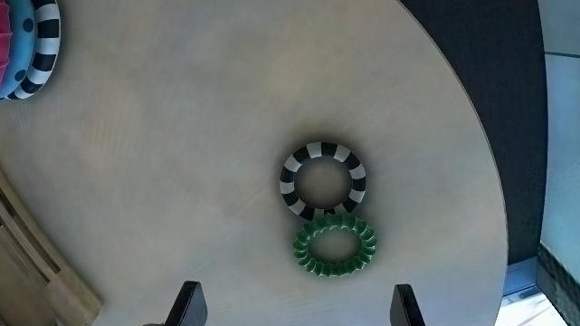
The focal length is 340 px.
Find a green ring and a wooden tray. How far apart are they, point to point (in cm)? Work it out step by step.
Green ring: at (328, 221), depth ≈ 23.1 cm
Wooden tray: at (19, 251), depth ≈ 27.7 cm
Offset across the image ≈ 35.6 cm
Depth offset = 27.7 − 23.1 = 4.6 cm
Distance = √(offset across the image² + depth offset²) = √(35.6² + 4.6²) = 35.9 cm
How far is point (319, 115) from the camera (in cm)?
22.5
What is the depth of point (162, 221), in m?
0.258
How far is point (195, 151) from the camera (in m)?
0.236
